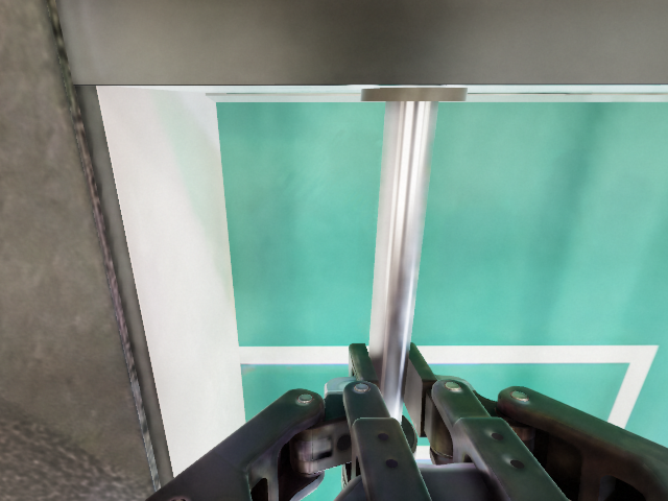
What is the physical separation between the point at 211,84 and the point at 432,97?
0.188 feet

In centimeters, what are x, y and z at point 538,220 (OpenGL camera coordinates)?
(11.3, 1.7, -21.4)

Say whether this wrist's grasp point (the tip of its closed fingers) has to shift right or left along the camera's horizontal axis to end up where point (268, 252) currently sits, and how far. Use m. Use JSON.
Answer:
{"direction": "left", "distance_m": 0.058}

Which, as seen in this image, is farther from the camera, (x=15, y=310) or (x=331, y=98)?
(x=331, y=98)

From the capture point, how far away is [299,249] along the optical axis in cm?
21.2

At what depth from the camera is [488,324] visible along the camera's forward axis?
0.783ft

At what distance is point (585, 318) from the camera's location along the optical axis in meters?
0.241

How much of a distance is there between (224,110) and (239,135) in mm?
14

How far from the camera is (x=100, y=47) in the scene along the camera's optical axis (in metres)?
0.074

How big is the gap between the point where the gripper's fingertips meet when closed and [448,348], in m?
0.094

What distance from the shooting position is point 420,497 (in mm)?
73

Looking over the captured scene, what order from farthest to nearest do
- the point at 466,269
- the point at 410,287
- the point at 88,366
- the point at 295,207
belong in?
the point at 466,269, the point at 295,207, the point at 410,287, the point at 88,366

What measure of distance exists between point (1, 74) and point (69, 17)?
1.9cm

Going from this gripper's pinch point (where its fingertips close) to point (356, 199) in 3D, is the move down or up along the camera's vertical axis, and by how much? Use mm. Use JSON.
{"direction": "up", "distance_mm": 77}

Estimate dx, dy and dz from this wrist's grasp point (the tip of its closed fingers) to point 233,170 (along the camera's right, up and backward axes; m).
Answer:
(-0.074, 0.092, -0.026)

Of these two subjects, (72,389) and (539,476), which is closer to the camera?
(539,476)

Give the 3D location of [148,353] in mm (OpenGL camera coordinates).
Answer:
(-54, -30, -104)

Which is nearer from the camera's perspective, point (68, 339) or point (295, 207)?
point (68, 339)

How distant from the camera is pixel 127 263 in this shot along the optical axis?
93 millimetres

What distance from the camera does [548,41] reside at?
0.080 m

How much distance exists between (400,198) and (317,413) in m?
0.070

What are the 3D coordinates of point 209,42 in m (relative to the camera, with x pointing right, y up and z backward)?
(-0.026, 0.043, -0.076)

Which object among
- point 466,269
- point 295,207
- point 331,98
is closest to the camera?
point 331,98

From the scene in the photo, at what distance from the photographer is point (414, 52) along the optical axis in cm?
7.9

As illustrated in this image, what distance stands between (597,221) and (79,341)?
0.820 ft

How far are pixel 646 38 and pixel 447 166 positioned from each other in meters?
0.118

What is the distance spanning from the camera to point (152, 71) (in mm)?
77
